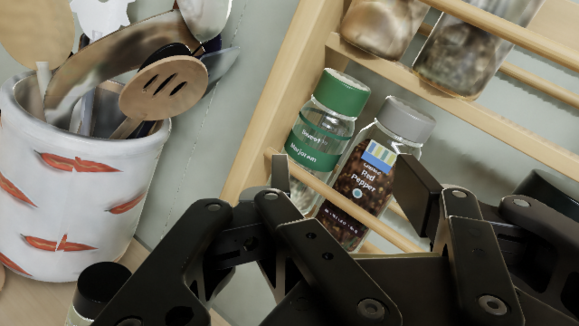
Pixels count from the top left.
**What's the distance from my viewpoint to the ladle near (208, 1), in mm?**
I'd say 258 millimeters.

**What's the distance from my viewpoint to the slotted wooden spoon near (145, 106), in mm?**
I'd say 288 millimeters.

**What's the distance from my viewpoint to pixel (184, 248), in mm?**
I'd say 97 millimeters.

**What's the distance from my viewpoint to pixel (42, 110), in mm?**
I'd say 372 millimeters.

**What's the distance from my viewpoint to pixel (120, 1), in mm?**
I'd say 352 millimeters.

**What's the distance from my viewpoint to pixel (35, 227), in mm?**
I'd say 326 millimeters.

